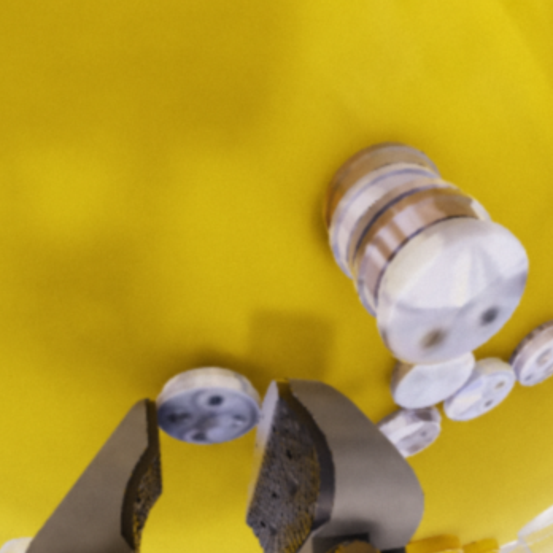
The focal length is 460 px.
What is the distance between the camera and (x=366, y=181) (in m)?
0.078

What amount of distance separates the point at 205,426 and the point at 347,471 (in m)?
0.048

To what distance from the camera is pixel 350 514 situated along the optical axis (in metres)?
0.068

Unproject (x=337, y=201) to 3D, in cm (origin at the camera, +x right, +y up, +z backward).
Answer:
(1.2, 1.4, -8.4)

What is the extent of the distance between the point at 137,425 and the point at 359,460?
0.153ft

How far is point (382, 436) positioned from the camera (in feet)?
0.245

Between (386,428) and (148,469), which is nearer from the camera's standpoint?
(148,469)

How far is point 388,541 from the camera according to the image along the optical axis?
0.073 metres

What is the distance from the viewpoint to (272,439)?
8.7cm

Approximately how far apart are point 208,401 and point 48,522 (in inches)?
1.76

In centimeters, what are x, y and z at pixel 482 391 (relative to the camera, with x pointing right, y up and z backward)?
(6.7, -3.7, -13.4)

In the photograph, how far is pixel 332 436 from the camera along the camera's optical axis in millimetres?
73

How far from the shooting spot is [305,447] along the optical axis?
75mm

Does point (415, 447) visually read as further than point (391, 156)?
Yes

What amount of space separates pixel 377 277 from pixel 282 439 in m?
0.037

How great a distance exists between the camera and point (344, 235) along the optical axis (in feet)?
0.265

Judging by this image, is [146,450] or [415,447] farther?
[415,447]
